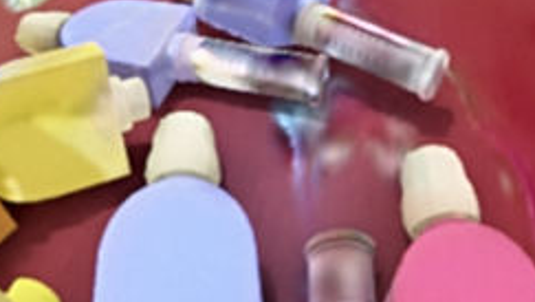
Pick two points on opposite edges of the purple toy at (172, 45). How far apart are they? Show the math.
True span ~ 4.6 cm
Edge pixels: (167, 94), (178, 4)
Apparent span = sqrt((178 - 167)**2 + (94 - 4)**2) = 91 px
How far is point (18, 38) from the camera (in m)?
0.24
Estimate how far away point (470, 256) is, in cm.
14.0
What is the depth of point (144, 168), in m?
0.20
